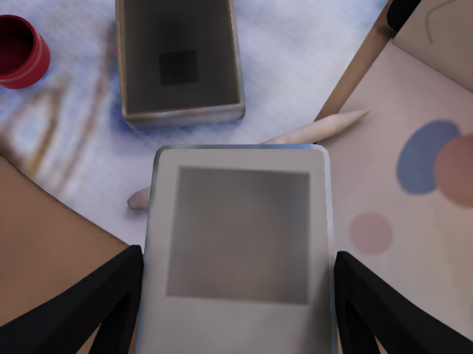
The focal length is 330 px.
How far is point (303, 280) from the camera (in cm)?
10.8
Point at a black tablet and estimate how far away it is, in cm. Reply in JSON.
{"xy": [402, 13], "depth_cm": 19.9}
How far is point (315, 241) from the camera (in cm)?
11.2
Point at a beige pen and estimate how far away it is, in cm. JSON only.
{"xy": [300, 134], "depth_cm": 18.4}
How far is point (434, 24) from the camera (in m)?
0.191
